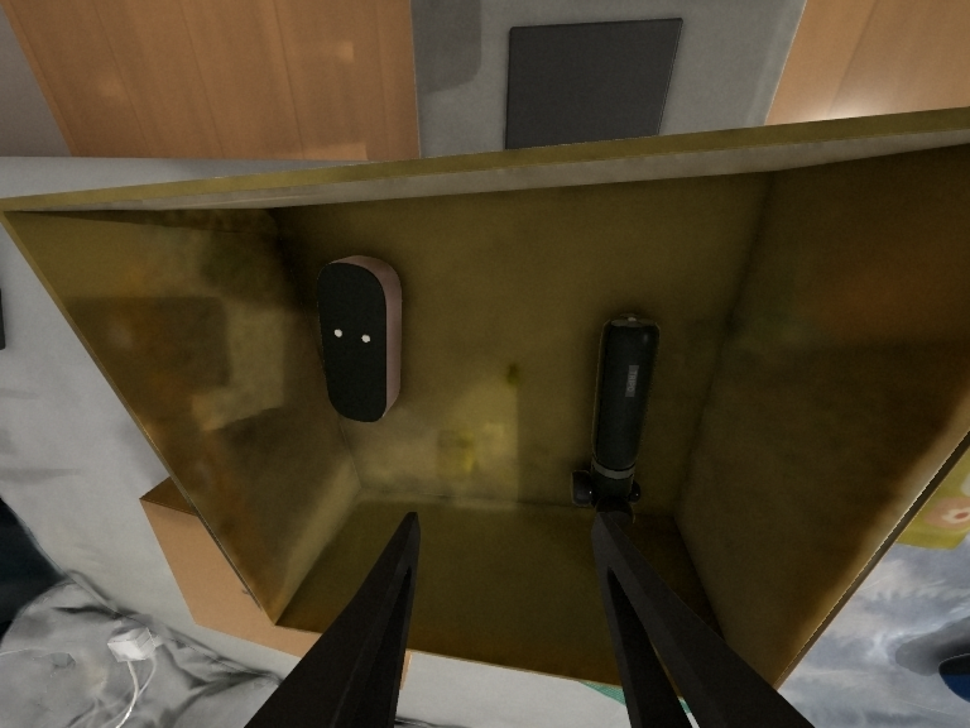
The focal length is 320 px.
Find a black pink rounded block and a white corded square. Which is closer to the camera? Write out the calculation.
Black pink rounded block: pixel (351, 341), depth ≈ 19.8 cm
White corded square: pixel (137, 642), depth ≈ 50.7 cm
Compare the depths: 19.8 < 50.7
Closer: black pink rounded block
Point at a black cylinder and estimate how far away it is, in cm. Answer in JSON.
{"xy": [622, 437], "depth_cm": 19.3}
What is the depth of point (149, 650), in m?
0.541
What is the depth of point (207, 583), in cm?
35.8
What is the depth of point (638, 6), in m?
0.365
